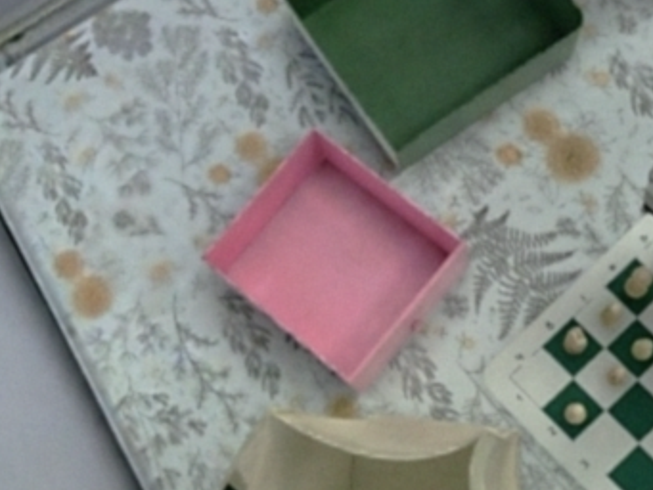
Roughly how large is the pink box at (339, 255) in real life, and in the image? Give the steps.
True span ≈ 17.9 cm
Endpoints: (260, 189), (421, 325)
Span in the image = √((421 − 260)² + (325 − 189)²) = 211 px
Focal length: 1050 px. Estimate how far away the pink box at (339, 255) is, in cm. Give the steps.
Depth = focal length × true span ÷ span in the image = 1050 × 17.9 ÷ 211 = 89.1 cm
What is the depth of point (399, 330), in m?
0.859
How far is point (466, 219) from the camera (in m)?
0.933
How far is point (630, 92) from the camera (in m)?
0.933
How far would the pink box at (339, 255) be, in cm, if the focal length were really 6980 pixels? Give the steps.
Depth = focal length × true span ÷ span in the image = 6980 × 17.9 ÷ 211 = 592.1 cm
